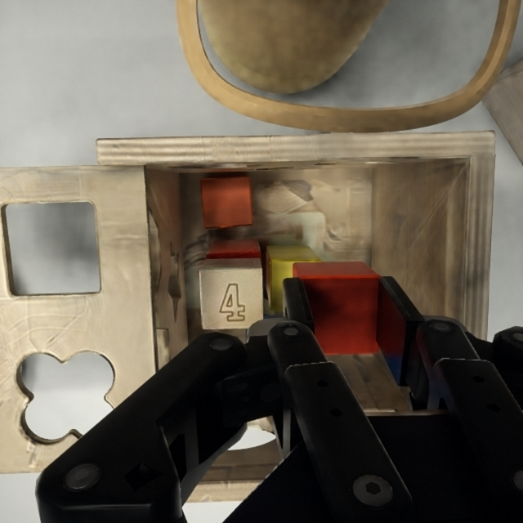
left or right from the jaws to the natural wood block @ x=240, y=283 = Left.
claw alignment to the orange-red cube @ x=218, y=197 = 49 mm to the left; 11 mm up.
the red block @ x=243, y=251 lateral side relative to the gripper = Left.
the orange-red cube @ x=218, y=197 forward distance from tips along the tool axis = 114 mm.
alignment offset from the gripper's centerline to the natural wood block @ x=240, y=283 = 36 mm to the left; 15 mm down.
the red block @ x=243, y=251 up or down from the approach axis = Down.
